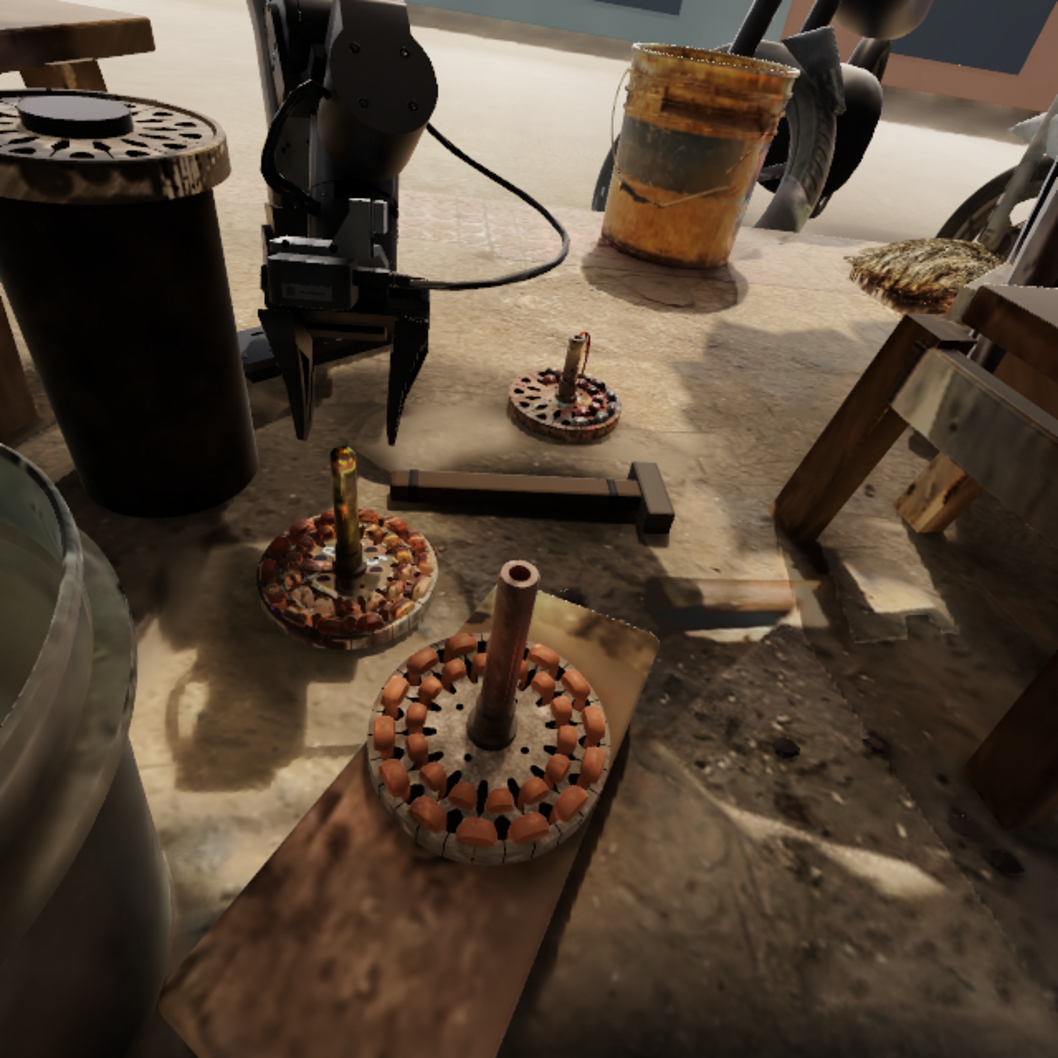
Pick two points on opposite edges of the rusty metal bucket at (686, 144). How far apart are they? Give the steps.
True size ≈ 38.5 cm
Edges: (648, 262), (718, 51)
Apparent size = √((718 − 648)² + (262 − 51)²) = 222 px
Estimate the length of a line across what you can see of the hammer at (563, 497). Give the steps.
True size ≈ 25.3 cm
Edges: (390, 497), (669, 497)
Apparent size = 669 − 390 = 279 px
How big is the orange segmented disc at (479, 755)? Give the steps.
True size ≈ 12.1 cm
Edges: (401, 831), (572, 666)
Apparent size = √((572 − 401)² + (831 − 666)²) = 238 px
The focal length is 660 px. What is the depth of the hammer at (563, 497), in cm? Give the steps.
Depth = focal length × true size ÷ apparent size = 660 × 25.3 ÷ 279 = 59.8 cm
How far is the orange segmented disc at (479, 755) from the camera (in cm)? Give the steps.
Depth = focal length × true size ÷ apparent size = 660 × 12.1 ÷ 238 = 33.6 cm
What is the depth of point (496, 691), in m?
0.303
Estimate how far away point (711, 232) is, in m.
1.104
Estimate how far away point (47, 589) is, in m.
0.253
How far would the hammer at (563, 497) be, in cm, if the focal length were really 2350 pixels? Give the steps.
Depth = focal length × true size ÷ apparent size = 2350 × 25.3 ÷ 279 = 213.1 cm
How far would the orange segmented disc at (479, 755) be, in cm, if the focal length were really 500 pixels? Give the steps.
Depth = focal length × true size ÷ apparent size = 500 × 12.1 ÷ 238 = 25.4 cm
